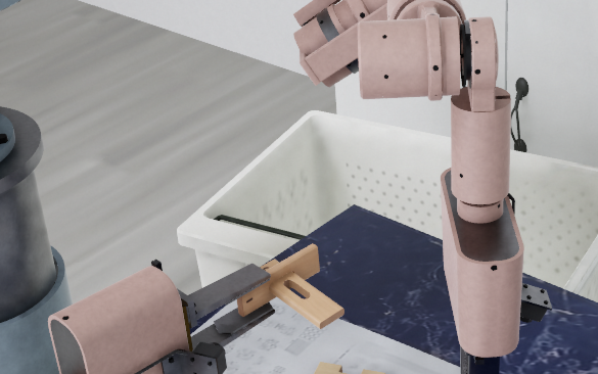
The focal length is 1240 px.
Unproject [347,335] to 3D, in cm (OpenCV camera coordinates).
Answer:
(4.8, 14.8, 123.5)

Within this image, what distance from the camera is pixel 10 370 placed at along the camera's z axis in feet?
4.077

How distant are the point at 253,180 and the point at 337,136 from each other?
0.183m

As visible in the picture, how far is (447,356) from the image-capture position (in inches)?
47.29

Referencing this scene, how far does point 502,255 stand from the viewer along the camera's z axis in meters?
0.965

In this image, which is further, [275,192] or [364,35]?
[275,192]

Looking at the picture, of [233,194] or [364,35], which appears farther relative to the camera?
[233,194]

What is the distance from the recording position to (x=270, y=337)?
1242 millimetres

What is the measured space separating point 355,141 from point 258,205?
191 millimetres

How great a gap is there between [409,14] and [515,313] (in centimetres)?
25.6

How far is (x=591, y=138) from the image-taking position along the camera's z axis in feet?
6.328

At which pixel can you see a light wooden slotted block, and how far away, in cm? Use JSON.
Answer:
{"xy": [315, 312], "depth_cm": 106.4}

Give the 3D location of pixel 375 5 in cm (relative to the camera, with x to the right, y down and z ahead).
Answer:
(7.3, -17.3, 118.7)

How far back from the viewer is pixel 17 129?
1.227m

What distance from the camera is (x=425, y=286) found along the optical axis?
4.265 ft

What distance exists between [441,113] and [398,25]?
47.92 inches

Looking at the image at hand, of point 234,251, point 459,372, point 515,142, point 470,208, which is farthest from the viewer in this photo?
point 515,142

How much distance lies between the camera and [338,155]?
6.202 feet
